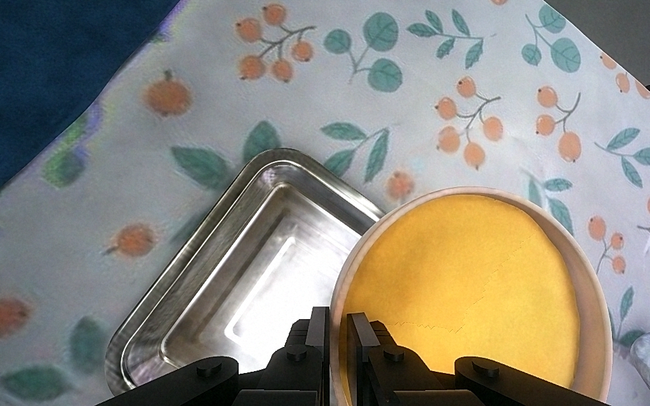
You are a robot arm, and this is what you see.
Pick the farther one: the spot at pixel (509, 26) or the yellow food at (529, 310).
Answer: The spot at pixel (509, 26).
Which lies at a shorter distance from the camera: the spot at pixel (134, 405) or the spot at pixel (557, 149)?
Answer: The spot at pixel (134, 405).
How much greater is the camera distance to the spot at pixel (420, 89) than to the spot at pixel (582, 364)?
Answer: 10.4 cm.
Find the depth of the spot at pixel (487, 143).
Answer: 22.0 cm.
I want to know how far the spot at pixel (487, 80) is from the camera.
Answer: 22.7 cm.
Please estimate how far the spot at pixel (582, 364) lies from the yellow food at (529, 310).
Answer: 3.0 cm.
